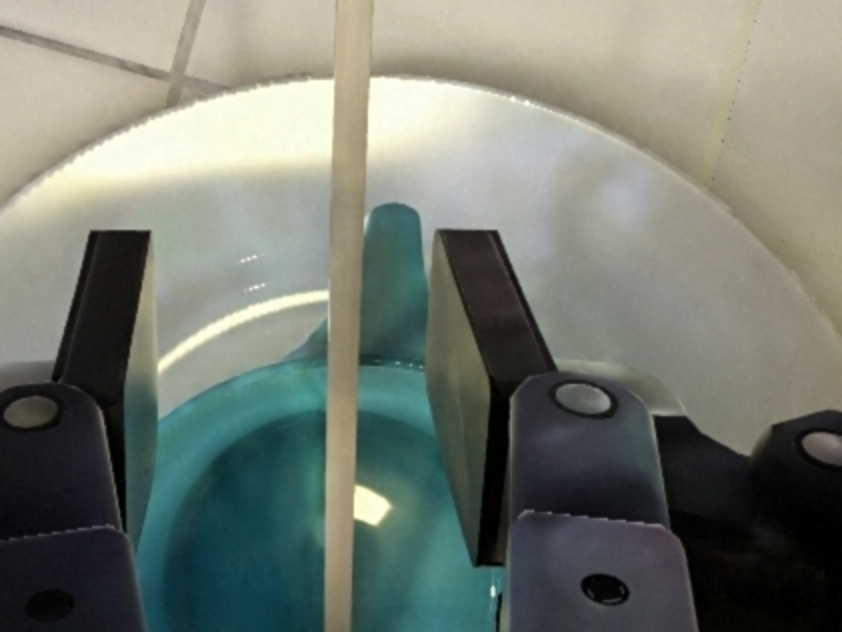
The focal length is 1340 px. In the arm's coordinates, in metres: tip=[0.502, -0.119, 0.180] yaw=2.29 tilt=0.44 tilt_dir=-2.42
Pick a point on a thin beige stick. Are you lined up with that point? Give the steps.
Thin beige stick: pixel (339, 609)
Going straight down, the gripper lands at: (279, 278)
Offset right in the image: about 0.010 m
Offset up in the image: about -0.057 m
Image right, in the arm's axes = (cos(yaw), sin(yaw)) = (cos(2.29), sin(2.29)) = (-0.659, 0.752)
Image up, in the arm's axes = (-sin(yaw), cos(yaw)) = (-0.752, -0.659)
Move = offset right * image right + offset up * image up = 0.010 * (-0.659, 0.752) + (-0.057) * (-0.752, -0.659) = (0.036, 0.045) m
New position = tip + move = (0.502, -0.119) + (0.036, 0.045) = (0.538, -0.074) m
Length of the move = sqrt(0.036^2 + 0.045^2) = 0.058 m
Lined up (within 0.02 m)? 0.058 >= 0.02, so no
